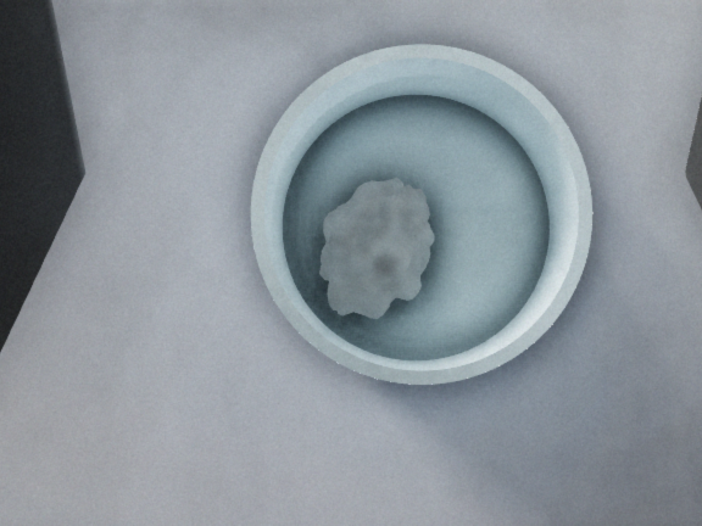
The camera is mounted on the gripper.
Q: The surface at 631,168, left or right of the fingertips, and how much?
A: 3.2 cm right
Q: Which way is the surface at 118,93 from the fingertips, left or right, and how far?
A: 3.6 cm left
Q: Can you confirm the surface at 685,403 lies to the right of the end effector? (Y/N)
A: Y
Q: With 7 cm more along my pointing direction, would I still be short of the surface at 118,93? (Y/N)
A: N
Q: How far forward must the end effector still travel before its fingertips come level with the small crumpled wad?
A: 0.8 cm
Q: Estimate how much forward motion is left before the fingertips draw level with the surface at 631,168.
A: 2.5 cm
